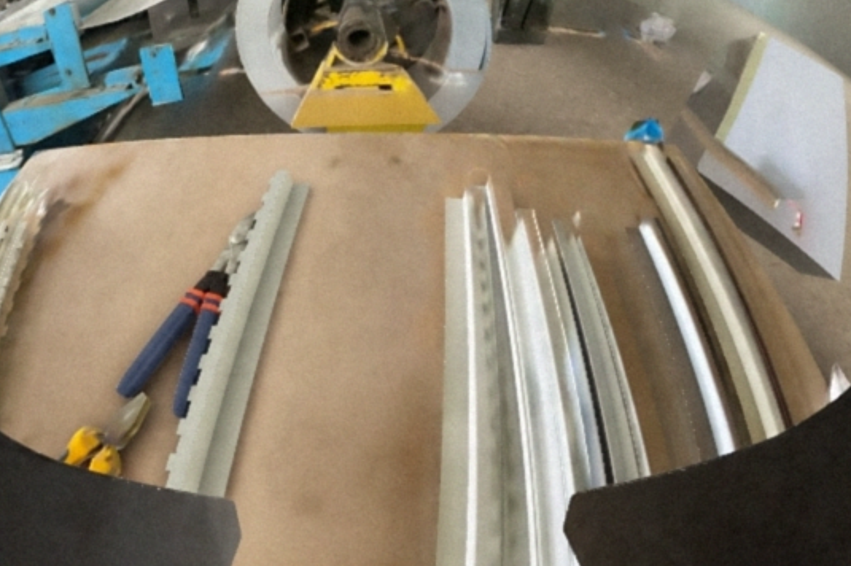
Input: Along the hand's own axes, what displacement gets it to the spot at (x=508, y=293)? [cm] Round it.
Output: In the tool frame, the offset from the fingertips to the spot at (x=508, y=293) is 12cm to the right, 4cm down and 34cm forward.
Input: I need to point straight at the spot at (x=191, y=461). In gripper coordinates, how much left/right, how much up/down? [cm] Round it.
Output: Aligning the claw with the spot at (x=191, y=461) in the tool frame takes 15cm to the left and 14cm down.
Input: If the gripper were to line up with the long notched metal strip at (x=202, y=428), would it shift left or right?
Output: Left for the long notched metal strip at (x=202, y=428).
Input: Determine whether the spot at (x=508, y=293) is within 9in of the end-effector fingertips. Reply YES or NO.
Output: NO.
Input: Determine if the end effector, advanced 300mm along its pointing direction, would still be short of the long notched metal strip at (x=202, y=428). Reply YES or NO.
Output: NO.
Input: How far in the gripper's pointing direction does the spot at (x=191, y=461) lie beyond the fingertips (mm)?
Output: Something like 197mm.
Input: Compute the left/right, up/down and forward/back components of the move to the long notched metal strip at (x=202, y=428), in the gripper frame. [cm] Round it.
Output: Move 14cm to the left, 12cm down and 22cm forward.
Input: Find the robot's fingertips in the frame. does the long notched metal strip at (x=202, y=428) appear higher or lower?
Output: The long notched metal strip at (x=202, y=428) is higher in the frame.
